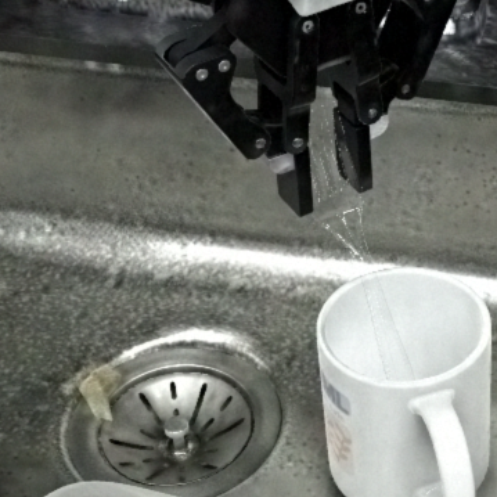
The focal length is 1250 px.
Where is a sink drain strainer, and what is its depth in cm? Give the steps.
Location: (213, 428)
Endpoints: (102, 424), (250, 434)
Apparent size = √((250 - 102)² + (434 - 424)²) = 148 px
True size ≈ 8.1 cm
Depth = focal length · true size / apparent size = 1250 · 8.1 / 148 = 68.4 cm
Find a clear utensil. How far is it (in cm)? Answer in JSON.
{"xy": [332, 209], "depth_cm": 57.6}
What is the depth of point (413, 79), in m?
0.555
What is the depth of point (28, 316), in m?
0.722
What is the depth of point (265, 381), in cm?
69.2
